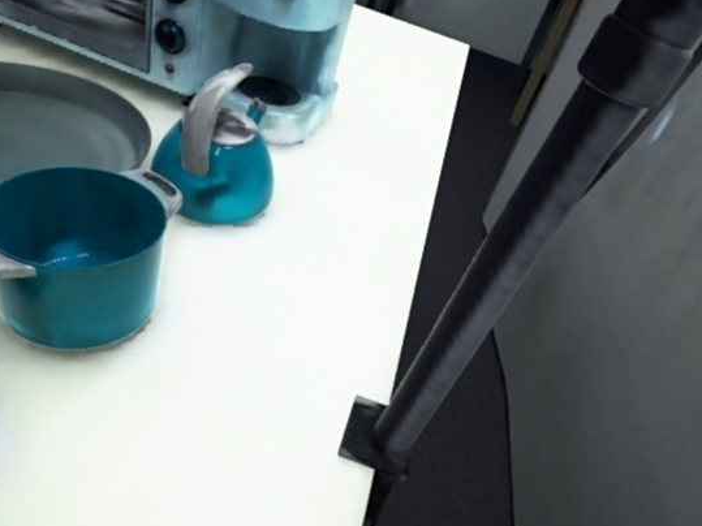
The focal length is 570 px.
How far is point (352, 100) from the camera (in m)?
0.859
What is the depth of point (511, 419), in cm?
145.7
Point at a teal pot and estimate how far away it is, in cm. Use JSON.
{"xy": [63, 285], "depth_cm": 34.7}
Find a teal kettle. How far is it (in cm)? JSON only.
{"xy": [246, 179], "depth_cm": 52.8}
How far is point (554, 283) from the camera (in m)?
1.429
